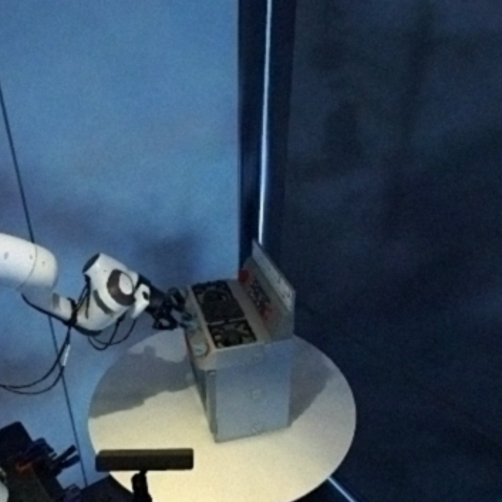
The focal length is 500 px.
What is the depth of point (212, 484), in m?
1.43
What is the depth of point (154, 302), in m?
1.39
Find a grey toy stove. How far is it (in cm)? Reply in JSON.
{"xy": [243, 350], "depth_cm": 140.1}
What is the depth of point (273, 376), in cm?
148.2
